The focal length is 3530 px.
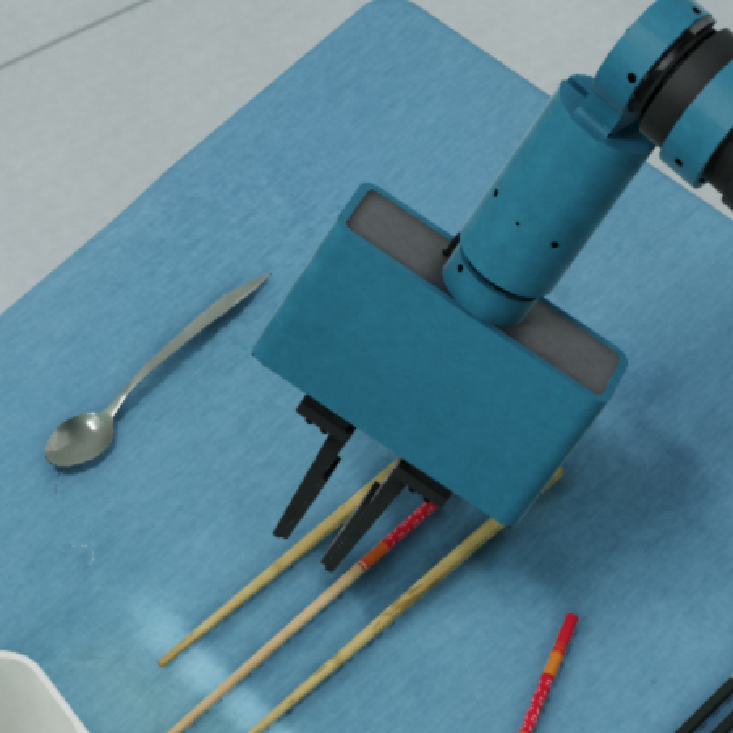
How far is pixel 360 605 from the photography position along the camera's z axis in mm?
1675

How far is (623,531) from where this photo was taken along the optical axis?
5.558 feet

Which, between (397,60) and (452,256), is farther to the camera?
(397,60)

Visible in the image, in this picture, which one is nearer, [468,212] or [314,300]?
[314,300]

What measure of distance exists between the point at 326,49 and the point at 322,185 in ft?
0.30

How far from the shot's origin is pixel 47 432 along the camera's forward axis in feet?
5.71

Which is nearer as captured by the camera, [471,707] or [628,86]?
[628,86]

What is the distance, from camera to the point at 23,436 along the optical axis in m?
1.74

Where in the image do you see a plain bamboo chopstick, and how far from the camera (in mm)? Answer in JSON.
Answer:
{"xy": [366, 635], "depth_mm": 1659}

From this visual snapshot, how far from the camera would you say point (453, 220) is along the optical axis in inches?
71.10

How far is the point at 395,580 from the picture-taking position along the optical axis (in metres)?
1.68

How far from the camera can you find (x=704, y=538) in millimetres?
1690

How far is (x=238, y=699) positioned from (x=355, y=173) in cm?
31.6

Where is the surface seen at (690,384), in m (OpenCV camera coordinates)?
(0.160, 0.009, 1.742)

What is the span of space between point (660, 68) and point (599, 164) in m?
0.05

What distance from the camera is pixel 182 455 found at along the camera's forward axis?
172.8 cm

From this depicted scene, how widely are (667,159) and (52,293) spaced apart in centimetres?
44.7

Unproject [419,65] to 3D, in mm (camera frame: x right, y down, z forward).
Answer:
(28, -159, 1866)
